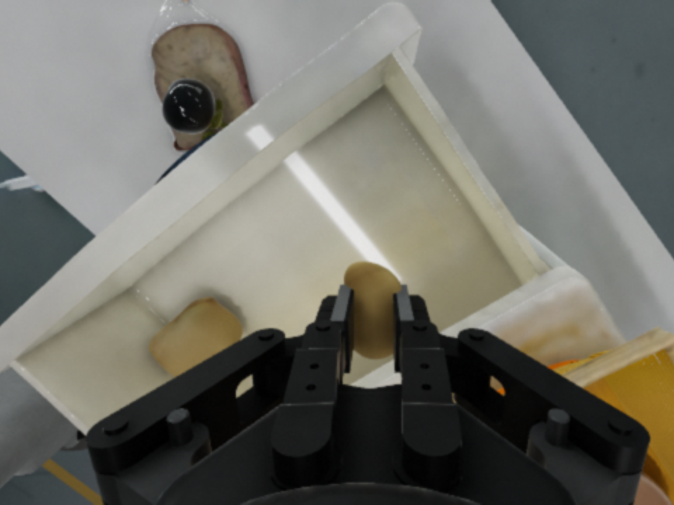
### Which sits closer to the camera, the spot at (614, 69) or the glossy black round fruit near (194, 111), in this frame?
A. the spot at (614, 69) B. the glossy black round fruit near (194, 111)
B

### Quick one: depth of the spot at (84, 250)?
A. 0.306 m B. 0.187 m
A

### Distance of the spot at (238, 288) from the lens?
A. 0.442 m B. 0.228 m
A

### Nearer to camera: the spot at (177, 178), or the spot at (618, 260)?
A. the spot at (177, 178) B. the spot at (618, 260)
A

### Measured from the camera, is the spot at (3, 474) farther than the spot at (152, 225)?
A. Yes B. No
A

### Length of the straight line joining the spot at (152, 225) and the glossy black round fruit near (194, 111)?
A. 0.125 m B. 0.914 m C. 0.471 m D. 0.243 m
D

